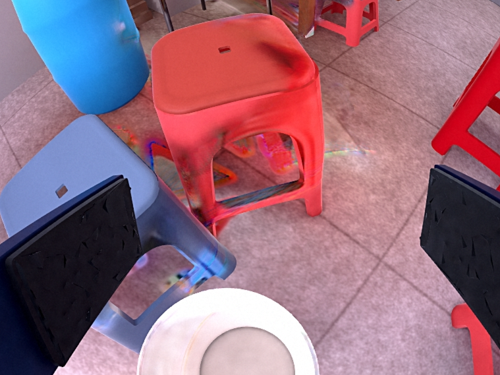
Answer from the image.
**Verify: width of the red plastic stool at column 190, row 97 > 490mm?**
No.

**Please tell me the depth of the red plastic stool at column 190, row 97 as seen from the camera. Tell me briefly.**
Looks like 485mm.

